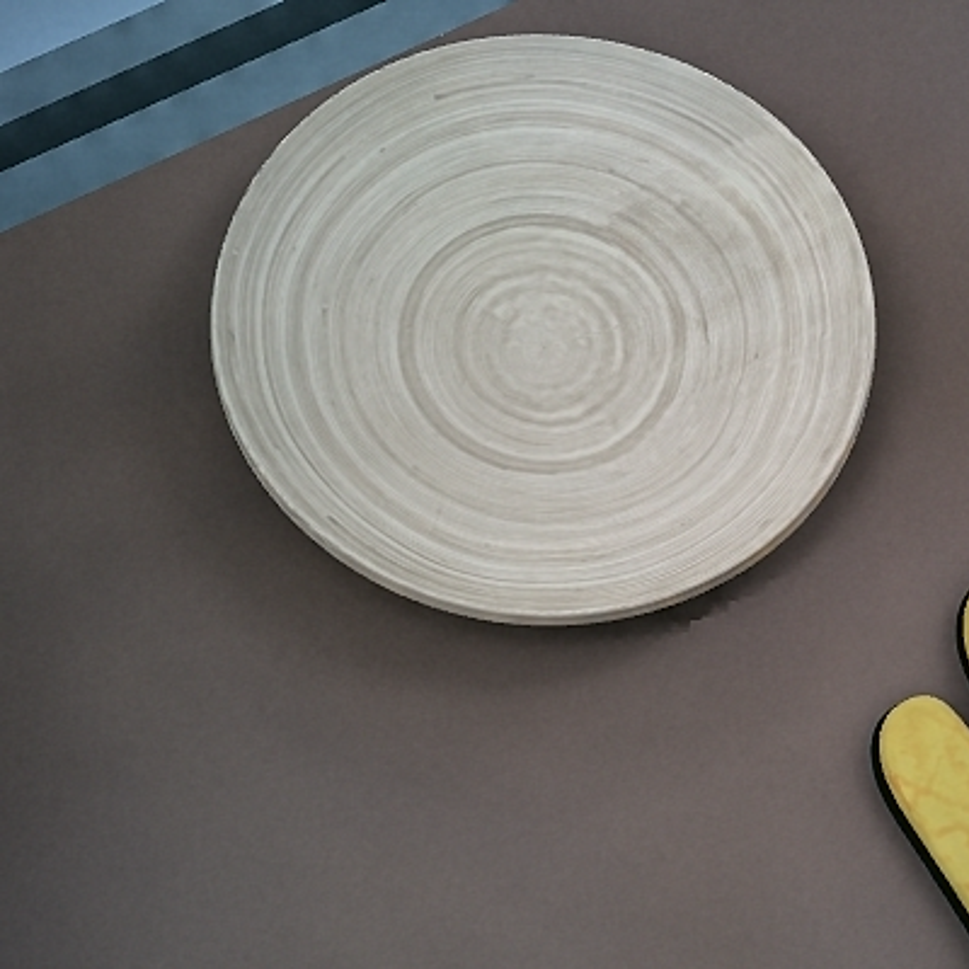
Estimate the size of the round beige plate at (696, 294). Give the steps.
Actual size: about 29.6 cm
Opposite edges: (211, 329), (874, 329)
Size in the image = 874 - 211 = 663 px
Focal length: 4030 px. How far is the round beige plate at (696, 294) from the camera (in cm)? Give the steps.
Depth = focal length * actual size / size in the image = 4030 * 29.6 / 663 = 179.9 cm
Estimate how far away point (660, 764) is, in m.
1.753
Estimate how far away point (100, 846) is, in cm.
171.7
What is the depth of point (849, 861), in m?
1.739
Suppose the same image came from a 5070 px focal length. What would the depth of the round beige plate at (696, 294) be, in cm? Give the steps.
Depth = focal length * actual size / size in the image = 5070 * 29.6 / 663 = 226.4 cm
